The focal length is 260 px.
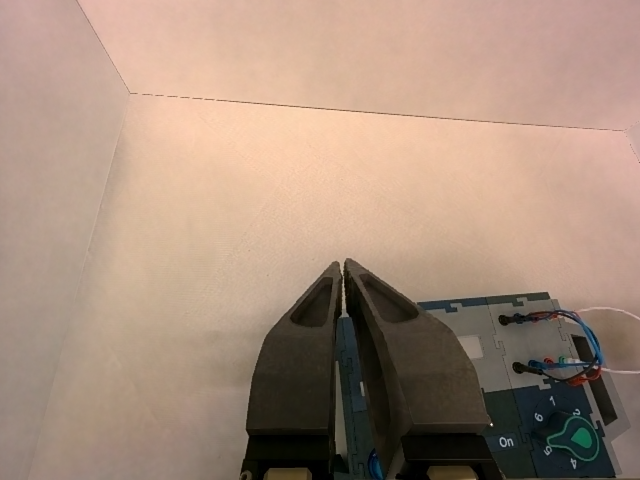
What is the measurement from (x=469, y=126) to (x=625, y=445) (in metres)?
0.606

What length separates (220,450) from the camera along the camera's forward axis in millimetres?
326

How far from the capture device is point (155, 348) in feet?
1.158

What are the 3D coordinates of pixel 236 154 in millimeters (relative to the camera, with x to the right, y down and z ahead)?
(-151, -155, 471)

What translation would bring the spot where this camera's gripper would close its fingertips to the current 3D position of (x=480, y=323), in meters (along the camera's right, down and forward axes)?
(0.197, 0.088, 0.205)

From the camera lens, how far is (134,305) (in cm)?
36.7

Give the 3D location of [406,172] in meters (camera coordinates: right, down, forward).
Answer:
(0.169, -0.132, 0.510)

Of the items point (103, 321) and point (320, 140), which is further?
point (320, 140)

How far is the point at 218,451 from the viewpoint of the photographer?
32.5 cm

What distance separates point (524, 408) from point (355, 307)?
345 millimetres

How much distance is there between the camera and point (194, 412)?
33.5cm

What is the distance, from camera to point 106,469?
305mm

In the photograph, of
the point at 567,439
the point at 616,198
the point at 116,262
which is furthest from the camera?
the point at 616,198

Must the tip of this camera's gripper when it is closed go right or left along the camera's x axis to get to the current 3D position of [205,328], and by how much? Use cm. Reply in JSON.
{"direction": "left", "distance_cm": 17.4}

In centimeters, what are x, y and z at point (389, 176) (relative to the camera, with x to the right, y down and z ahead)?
(13.4, -12.2, 50.1)

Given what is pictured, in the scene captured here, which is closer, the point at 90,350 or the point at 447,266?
the point at 90,350

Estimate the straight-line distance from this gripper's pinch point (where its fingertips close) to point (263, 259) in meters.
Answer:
0.299

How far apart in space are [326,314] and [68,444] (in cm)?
42.7

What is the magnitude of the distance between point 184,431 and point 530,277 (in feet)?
1.949

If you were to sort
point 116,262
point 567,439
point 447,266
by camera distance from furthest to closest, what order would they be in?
1. point 447,266
2. point 116,262
3. point 567,439

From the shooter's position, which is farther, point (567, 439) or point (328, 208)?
point (328, 208)

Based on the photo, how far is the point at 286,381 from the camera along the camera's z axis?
6.5 cm

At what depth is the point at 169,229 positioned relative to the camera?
40.9cm

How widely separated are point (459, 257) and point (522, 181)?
0.246 meters

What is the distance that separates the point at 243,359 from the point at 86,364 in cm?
19.7

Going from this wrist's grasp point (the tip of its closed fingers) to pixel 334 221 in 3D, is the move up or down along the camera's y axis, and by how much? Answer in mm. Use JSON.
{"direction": "up", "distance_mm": 52}

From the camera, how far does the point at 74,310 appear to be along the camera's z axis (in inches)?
13.96
